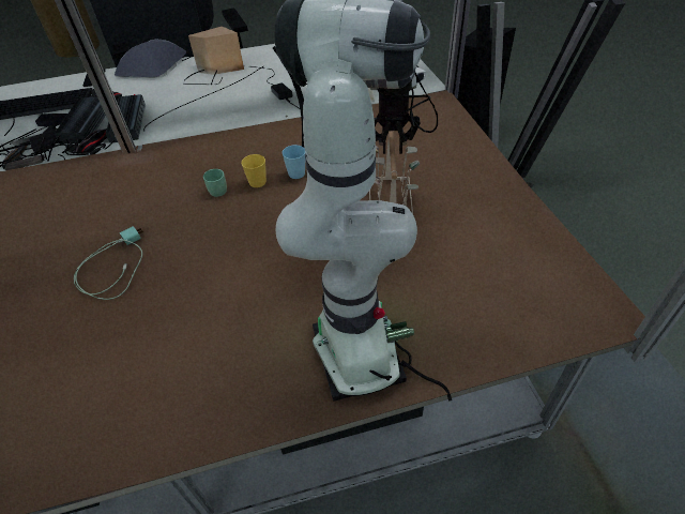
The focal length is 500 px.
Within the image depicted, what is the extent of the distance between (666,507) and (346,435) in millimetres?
1025

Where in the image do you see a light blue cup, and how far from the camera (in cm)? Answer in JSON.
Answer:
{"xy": [290, 152], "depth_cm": 159.9}

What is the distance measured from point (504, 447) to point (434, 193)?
2.992 ft

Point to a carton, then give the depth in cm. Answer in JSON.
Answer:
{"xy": [212, 54], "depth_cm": 206.5}

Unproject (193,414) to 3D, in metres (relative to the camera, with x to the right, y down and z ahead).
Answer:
(-0.320, 0.338, 1.075)

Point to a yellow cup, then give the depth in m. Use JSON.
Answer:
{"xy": [257, 178], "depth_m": 1.553}

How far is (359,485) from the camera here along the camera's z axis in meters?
1.660

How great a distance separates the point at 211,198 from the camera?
1562 millimetres

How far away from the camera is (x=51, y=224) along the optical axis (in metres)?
1.515

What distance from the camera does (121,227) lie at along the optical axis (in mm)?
1490

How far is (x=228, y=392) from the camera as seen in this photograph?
1107mm

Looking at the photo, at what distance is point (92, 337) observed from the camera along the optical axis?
122.4 centimetres

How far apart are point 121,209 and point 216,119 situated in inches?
21.46

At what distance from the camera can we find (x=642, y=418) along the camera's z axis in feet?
5.807

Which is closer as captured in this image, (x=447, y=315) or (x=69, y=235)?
(x=447, y=315)

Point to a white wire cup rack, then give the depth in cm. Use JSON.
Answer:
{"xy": [392, 172], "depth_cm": 129.4}

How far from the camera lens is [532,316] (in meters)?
1.206

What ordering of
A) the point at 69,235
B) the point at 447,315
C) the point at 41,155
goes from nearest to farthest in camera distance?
the point at 447,315 < the point at 69,235 < the point at 41,155

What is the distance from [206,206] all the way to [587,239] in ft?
5.836

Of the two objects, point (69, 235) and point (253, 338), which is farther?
point (69, 235)

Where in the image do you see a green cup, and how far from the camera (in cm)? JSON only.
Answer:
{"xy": [215, 189], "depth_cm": 153.7}

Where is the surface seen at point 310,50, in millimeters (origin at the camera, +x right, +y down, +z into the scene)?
(-44, -289, 703)
